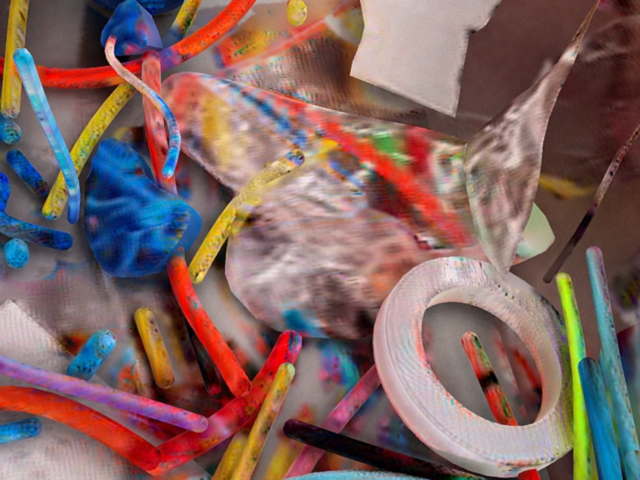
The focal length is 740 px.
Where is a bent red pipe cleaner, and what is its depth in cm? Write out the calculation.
Position in the image: (287, 342)
Endpoints: (155, 475), (301, 345)
Span in pixels = sqrt((301 - 155)^2 + (475 - 345)^2) = 195 px
Physical span: about 6.1 cm
Distance = focal length * physical span / span in pixels = 740 * 6.1 / 195 = 23.1 cm
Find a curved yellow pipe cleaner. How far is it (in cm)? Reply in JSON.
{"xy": [80, 158], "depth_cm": 26.4}
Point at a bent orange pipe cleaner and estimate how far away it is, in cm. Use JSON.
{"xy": [62, 410], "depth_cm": 21.9}
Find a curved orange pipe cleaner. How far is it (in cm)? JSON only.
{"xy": [211, 36], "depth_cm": 28.2}
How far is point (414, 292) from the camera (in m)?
0.25
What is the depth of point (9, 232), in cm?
24.7
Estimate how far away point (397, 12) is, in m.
0.31
